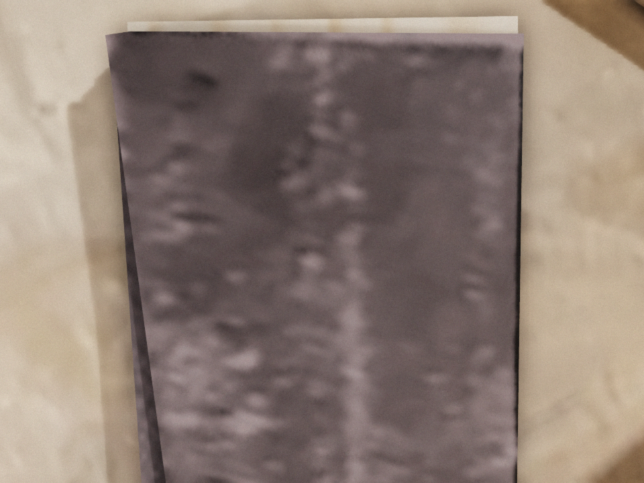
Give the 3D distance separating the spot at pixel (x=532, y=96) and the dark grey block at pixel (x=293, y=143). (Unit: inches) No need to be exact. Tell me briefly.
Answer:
It comes to 2 inches.
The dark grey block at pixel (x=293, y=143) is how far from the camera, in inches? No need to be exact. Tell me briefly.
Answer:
I'd say 4 inches.
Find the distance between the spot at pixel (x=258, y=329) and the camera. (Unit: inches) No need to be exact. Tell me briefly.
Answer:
Estimated at 5 inches.
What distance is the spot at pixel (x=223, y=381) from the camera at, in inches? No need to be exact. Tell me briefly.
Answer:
About 5 inches.
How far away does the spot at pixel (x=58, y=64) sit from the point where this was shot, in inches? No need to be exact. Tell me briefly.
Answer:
The camera is 5 inches from the spot at pixel (x=58, y=64).
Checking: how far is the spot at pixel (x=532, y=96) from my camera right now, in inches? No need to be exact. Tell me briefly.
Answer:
About 5 inches.
